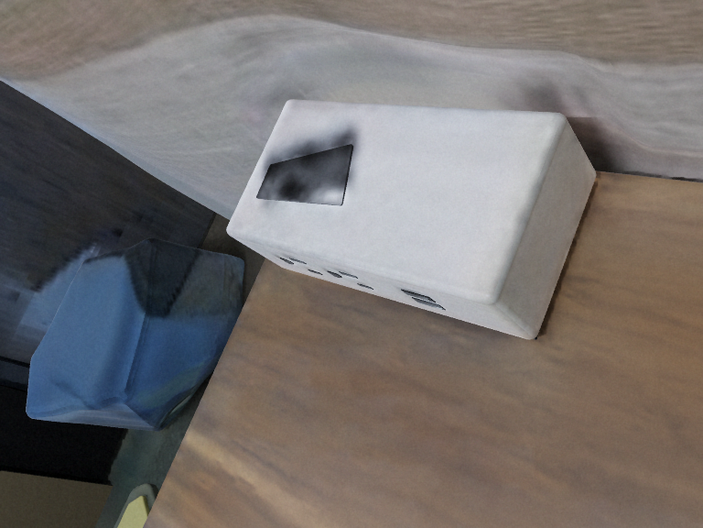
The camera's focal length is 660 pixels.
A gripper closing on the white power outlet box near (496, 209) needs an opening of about 8 cm.
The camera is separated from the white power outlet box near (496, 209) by 22 cm.
